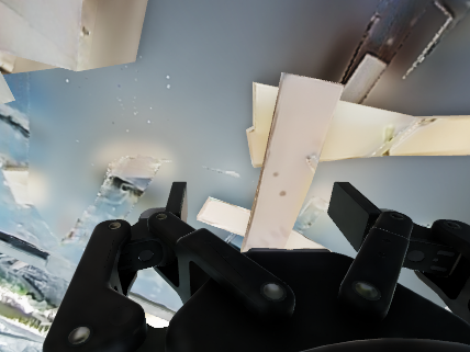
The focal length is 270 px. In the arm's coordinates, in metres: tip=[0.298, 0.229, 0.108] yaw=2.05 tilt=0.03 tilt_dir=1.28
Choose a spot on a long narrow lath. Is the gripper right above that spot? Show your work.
Long narrow lath: pixel (233, 219)
Spot straight below the gripper: (228, 120)
Offset right in the image ≈ 0.012 m
Offset up in the image ≈ -0.139 m
Image right, in the arm's axes = (cos(yaw), sin(yaw)) = (cos(2.05), sin(2.05)) = (-0.461, 0.887)
Image up, in the arm's axes = (-sin(yaw), cos(yaw)) = (-0.887, -0.461)
Move = offset right × image right + offset up × image up = 0.012 × (-0.461, 0.887) + (-0.139) × (-0.887, -0.461) = (0.118, 0.075) m
New position = tip + move = (0.298, 0.229) + (0.118, 0.075) = (0.416, 0.304) m
Length of the move = √(0.118² + 0.075²) = 0.140 m
Lined up (within 0.02 m)? 0.140 ≥ 0.02, so no
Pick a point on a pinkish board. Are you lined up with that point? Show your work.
Pinkish board: pixel (288, 173)
Spot straight below the gripper: (228, 120)
Offset right in the image ≈ 0.077 m
Offset up in the image ≈ -0.062 m
Image right, in the arm's axes = (cos(yaw), sin(yaw)) = (cos(2.05), sin(2.05)) = (-0.461, 0.887)
Image up, in the arm's axes = (-sin(yaw), cos(yaw)) = (-0.887, -0.461)
Move = offset right × image right + offset up × image up = 0.077 × (-0.461, 0.887) + (-0.062) × (-0.887, -0.461) = (0.019, 0.097) m
New position = tip + move = (0.298, 0.229) + (0.019, 0.097) = (0.317, 0.326) m
Length of the move = √(0.019² + 0.097²) = 0.099 m
Lined up (within 0.02 m)? 0.099 ≥ 0.02, so no
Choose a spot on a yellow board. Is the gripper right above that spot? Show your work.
Yellow board: pixel (400, 133)
Spot straight below the gripper: (228, 120)
Offset right in the image ≈ 0.212 m
Offset up in the image ≈ -0.014 m
Image right, in the arm's axes = (cos(yaw), sin(yaw)) = (cos(2.05), sin(2.05)) = (-0.461, 0.887)
Image up, in the arm's axes = (-sin(yaw), cos(yaw)) = (-0.887, -0.461)
Move = offset right × image right + offset up × image up = 0.212 × (-0.461, 0.887) + (-0.014) × (-0.887, -0.461) = (-0.085, 0.194) m
New position = tip + move = (0.298, 0.229) + (-0.085, 0.194) = (0.213, 0.423) m
Length of the move = √((-0.085)² + 0.194²) = 0.212 m
Lined up (within 0.02 m)? 0.212 ≥ 0.02, so no
